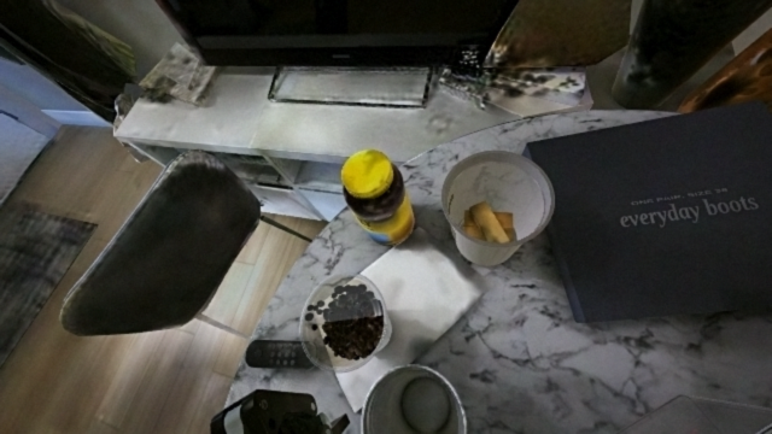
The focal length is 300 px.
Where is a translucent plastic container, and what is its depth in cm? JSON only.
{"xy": [462, 187], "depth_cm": 39.6}
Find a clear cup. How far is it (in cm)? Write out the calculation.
Pixel: (357, 308)
Edges: (308, 358), (377, 289)
Size in the image = √((377 - 308)² + (358 - 289)²) = 98 px
Actual size ≈ 9.9 cm
Distance from the camera = focal length · actual size / size in the image = 300 · 9.9 / 98 = 30.3 cm
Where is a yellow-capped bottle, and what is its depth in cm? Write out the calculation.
Pixel: (392, 226)
Edges: (358, 221), (408, 195)
Size in the image = √((408 - 358)² + (221 - 195)²) = 56 px
Actual size ≈ 7.5 cm
Distance from the camera = focal length · actual size / size in the image = 300 · 7.5 / 56 = 40.2 cm
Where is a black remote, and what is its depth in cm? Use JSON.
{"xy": [267, 350], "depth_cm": 43.7}
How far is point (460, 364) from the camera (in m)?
0.39
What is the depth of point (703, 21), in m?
0.45
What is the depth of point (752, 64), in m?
0.48
